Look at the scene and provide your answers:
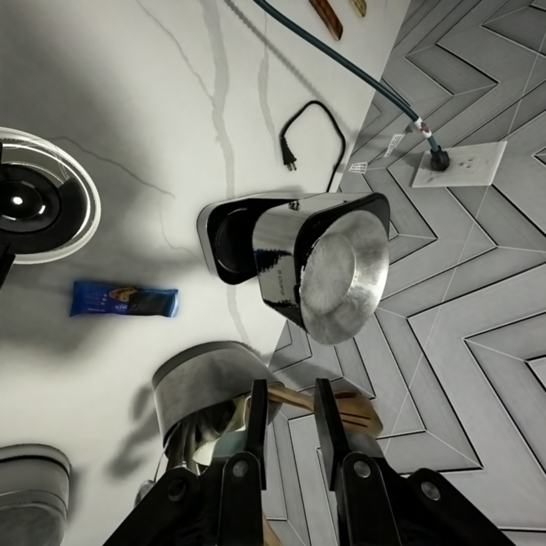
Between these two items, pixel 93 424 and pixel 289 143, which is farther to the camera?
pixel 289 143

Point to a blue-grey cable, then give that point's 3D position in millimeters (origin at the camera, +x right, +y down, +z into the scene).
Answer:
[307,37], at (48, -331, 342)

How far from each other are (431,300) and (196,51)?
1.737ft

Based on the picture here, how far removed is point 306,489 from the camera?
0.465 meters

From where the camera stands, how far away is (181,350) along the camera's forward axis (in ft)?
1.486

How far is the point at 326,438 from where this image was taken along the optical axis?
98 millimetres

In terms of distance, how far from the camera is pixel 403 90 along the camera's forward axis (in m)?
0.565

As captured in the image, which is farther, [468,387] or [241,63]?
[241,63]

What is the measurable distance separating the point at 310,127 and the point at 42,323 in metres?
0.570

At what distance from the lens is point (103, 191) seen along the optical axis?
32.5 cm

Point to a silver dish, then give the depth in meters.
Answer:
(358, 242), 0.265 meters

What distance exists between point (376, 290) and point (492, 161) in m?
0.335

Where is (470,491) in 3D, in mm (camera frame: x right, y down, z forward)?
(258, 285, 319)

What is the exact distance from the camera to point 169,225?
0.387 metres

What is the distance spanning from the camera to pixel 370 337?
461 millimetres

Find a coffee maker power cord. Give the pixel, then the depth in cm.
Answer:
(291, 158), 47.9 cm

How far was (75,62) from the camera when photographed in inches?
11.06

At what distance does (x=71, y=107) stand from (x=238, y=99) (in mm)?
236

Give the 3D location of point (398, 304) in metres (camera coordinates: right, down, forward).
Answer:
(0.228, 0.057, 0.444)

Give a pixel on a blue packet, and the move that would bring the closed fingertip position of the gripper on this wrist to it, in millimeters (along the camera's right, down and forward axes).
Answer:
(99, 292), offset (-250, -34, 215)

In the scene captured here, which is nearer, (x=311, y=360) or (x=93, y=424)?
(x=93, y=424)

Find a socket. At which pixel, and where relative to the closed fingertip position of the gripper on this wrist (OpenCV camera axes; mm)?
(465, 170), offset (324, -238, 296)
